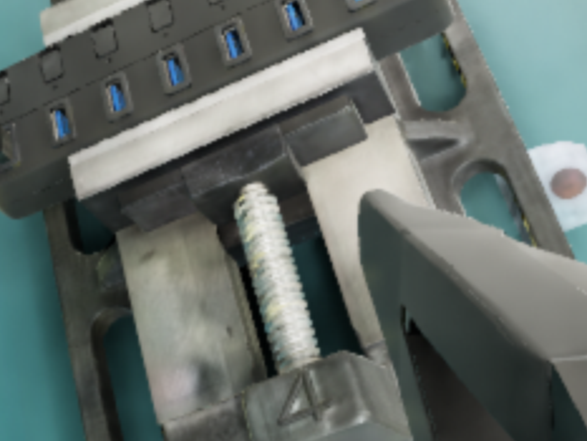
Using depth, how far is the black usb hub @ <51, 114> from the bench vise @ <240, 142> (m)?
0.068

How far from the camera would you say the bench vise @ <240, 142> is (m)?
0.363

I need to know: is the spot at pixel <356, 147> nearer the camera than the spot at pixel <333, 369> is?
No

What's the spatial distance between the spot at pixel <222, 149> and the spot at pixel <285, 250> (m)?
0.038

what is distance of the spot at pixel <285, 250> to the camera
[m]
0.353

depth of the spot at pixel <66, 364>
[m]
0.410

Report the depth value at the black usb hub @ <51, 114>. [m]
0.385

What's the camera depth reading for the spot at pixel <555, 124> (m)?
0.389

